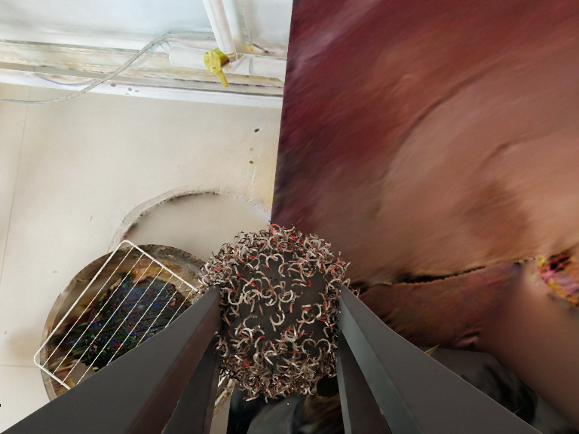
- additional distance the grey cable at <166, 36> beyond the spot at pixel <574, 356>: 41.7 centimetres
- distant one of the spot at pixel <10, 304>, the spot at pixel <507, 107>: The spot at pixel <10, 304>
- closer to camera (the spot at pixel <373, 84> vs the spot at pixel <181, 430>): The spot at pixel <181, 430>
